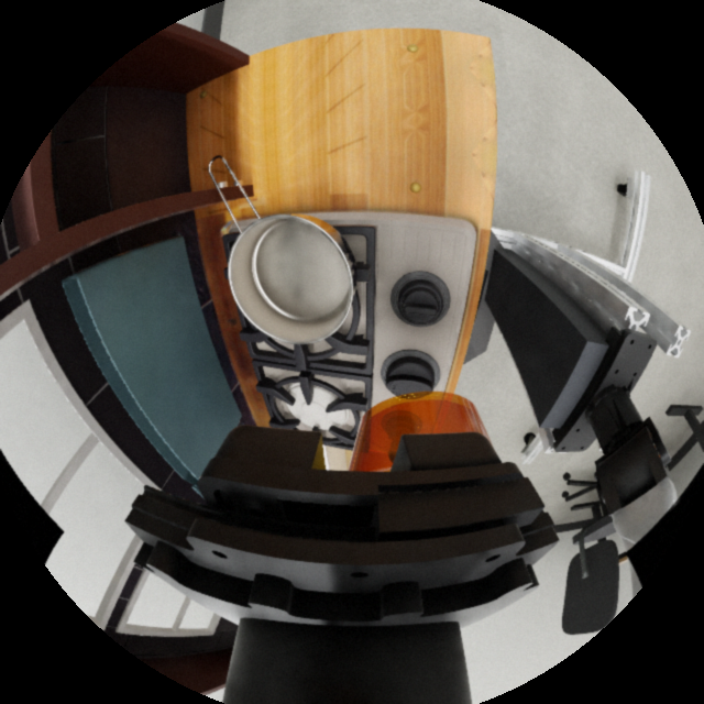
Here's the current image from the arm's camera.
Report the depth difference of the surface at <572, 468> with respect to the surface at <470, 167>. Tell me briefly. Answer: 984 mm, approximately.
Give me the range from the camera to the knob located at <398, 372>. Tell me briefly. Answer: 247 mm.
which one is more distant the surface at <494, 549> or the surface at <385, 303>
Tell me briefly. Answer: The surface at <385, 303> is more distant.
Identify whichever of the surface at <531, 188> and the surface at <297, 121> lies farther from the camera. Tell me briefly. Answer: I'd go with the surface at <531, 188>.
